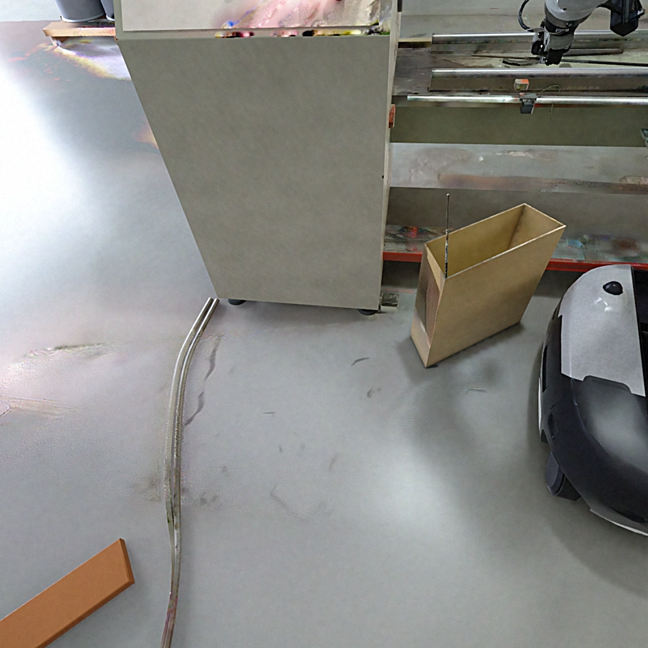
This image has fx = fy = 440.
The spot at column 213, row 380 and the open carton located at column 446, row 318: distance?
Approx. 0.80 meters
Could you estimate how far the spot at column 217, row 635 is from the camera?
Approx. 1.07 meters
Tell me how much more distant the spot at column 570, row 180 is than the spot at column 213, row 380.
Approx. 0.47 meters
